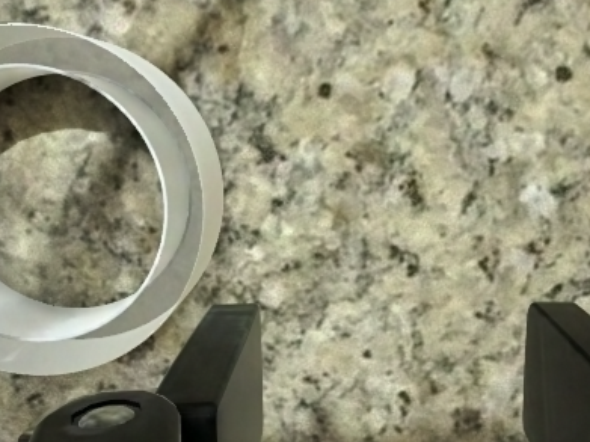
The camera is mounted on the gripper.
[INFO] hand lateral shift for the white tape roll at 100,338: left by 7.7 centimetres
[INFO] the white tape roll at 100,338 observed depth: 18.5 centimetres
[INFO] jaw tips to the spot at 485,156 forward along the gripper's pointing direction: 11.1 centimetres
[INFO] TCP to the spot at 334,157 along tool axis: 11.1 centimetres
